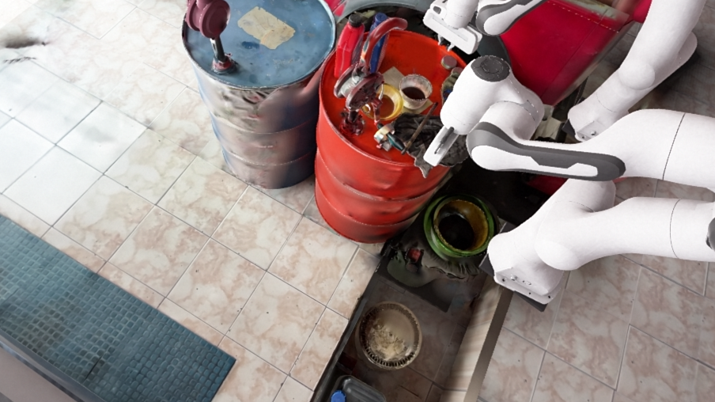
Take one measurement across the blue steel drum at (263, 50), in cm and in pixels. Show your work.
Physical size ~ 56.1 cm
Opposite edges: (195, 75), (336, 24)
Size in the image = sqrt((336 - 195)**2 + (75 - 24)**2) = 150 px
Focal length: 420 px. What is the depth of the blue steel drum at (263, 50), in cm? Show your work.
Distance = focal length * physical size / size in the image = 420 * 56.1 / 150 = 157.1 cm
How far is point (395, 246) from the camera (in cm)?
209.5
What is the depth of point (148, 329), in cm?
185.2
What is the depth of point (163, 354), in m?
1.812
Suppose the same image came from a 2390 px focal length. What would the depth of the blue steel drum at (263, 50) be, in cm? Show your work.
Distance = focal length * physical size / size in the image = 2390 * 56.1 / 150 = 893.9 cm
